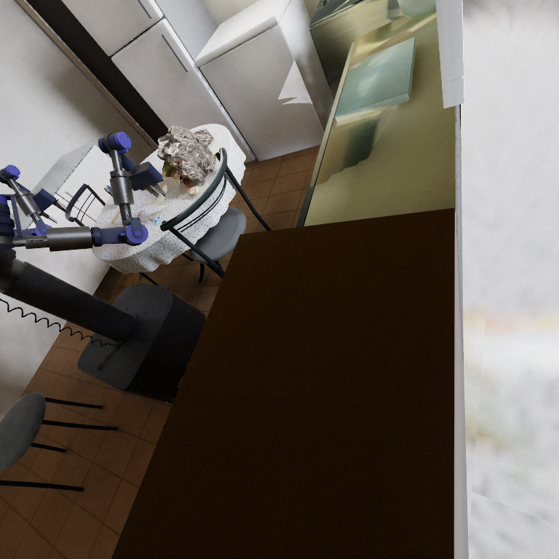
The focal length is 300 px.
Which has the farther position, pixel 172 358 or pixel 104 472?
pixel 104 472

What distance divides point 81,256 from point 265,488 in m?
2.68

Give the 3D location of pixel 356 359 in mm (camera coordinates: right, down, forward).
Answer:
(140, 145, 549)

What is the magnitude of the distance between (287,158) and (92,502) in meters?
2.72

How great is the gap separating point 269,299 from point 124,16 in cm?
240.2

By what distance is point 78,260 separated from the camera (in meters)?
2.53

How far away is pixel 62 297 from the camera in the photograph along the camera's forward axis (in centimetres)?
138.3

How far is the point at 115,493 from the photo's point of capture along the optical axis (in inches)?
65.33

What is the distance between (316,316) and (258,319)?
147mm

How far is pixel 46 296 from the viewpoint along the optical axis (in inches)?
52.57

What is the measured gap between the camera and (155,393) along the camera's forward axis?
5.212 feet

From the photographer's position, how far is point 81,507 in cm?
171.9

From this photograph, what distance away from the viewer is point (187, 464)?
59.8cm

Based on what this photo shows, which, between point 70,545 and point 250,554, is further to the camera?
point 70,545

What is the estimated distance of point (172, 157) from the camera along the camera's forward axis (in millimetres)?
1364

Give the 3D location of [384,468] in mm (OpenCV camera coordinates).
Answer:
(155, 279, 445)

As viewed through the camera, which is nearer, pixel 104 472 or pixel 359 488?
pixel 359 488
